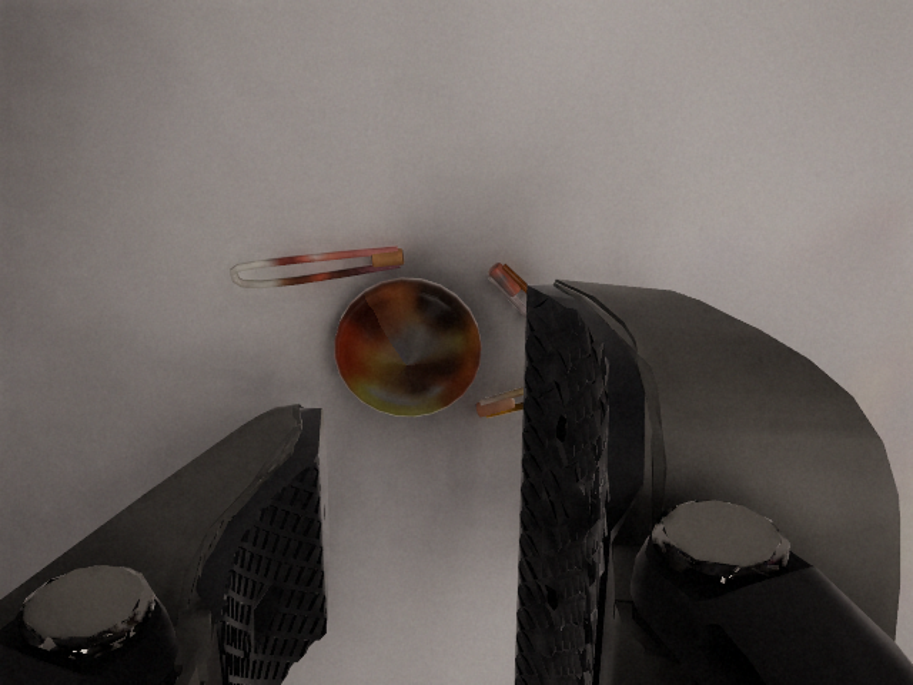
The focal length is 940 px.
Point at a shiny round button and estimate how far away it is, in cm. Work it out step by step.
Pixel: (403, 337)
Edge pixels: (333, 346), (481, 346)
Size in pixels = 481 - 333 = 148 px
Real size ≈ 1.9 cm
Depth = focal length · real size / size in pixels = 940 · 1.9 / 148 = 12.1 cm
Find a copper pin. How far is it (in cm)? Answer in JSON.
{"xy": [507, 274], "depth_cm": 12.3}
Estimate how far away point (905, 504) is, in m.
0.141
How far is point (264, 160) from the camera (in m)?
0.119
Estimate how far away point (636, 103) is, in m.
0.116
